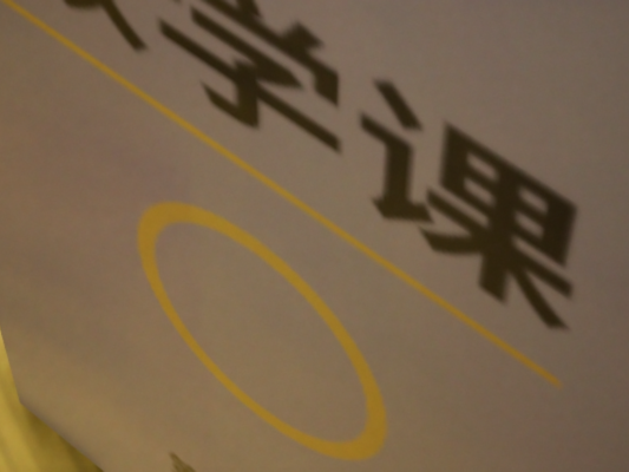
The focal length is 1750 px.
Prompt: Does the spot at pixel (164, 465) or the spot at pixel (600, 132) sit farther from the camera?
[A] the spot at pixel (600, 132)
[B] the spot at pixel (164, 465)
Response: [B] the spot at pixel (164, 465)

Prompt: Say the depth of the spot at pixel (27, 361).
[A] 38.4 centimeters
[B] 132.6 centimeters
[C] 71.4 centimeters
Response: [A] 38.4 centimeters

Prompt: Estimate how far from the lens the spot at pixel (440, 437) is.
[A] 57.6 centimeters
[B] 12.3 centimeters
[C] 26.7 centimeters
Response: [C] 26.7 centimeters

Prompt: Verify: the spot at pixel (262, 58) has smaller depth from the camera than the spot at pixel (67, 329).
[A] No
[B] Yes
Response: [B] Yes

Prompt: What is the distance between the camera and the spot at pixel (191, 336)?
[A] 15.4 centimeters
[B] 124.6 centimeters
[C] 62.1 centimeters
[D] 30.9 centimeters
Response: [D] 30.9 centimeters

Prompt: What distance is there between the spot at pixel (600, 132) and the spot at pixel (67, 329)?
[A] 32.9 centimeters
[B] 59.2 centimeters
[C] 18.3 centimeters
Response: [C] 18.3 centimeters

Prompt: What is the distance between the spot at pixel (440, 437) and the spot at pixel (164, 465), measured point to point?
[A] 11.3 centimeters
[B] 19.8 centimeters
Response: [A] 11.3 centimeters

